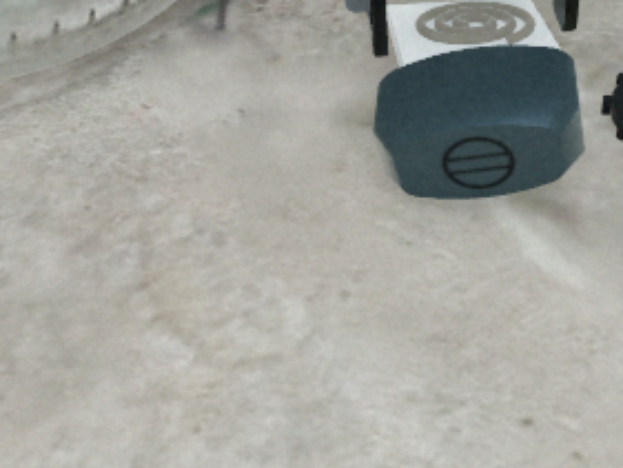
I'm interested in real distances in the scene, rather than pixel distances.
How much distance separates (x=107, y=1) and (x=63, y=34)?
0.028 m

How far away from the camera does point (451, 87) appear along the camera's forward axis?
441mm

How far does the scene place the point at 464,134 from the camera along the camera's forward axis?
1.416 feet

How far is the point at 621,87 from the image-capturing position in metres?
0.492

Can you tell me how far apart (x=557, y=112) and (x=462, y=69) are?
47 mm

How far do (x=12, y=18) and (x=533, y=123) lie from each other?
257mm

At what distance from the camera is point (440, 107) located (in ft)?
1.431

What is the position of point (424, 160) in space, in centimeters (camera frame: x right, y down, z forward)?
(4.9, -3.2, 44.6)

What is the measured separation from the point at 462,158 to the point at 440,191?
0.023 m

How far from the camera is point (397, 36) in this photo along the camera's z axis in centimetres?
51.4

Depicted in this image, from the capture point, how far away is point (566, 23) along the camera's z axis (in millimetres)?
491

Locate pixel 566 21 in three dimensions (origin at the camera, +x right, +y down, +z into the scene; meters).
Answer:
(0.123, -0.103, 0.490)

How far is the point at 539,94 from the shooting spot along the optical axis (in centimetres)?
42.8

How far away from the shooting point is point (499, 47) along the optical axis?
0.451 m
